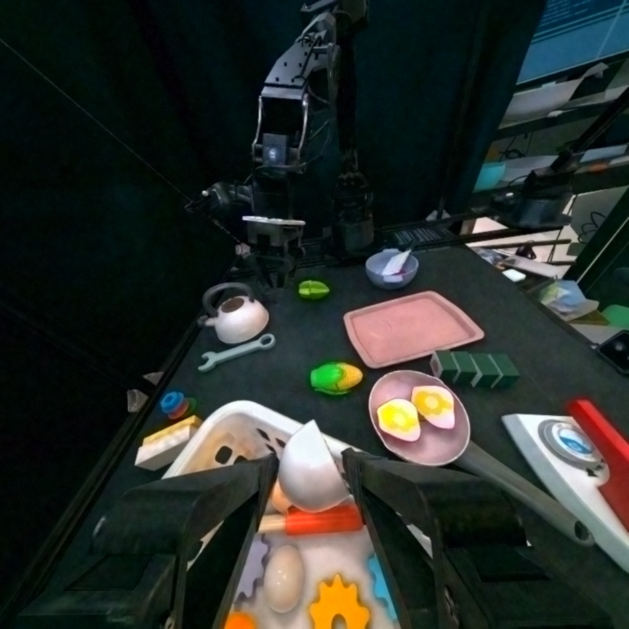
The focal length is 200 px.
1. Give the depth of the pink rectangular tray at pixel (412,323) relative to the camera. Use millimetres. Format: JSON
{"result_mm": 396}
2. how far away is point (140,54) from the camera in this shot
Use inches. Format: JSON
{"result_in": 17.8}
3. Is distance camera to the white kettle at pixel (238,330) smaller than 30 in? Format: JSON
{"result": true}
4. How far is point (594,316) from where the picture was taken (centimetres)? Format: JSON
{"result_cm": 81.5}
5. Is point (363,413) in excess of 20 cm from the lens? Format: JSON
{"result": true}
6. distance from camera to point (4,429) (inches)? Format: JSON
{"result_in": 8.6}
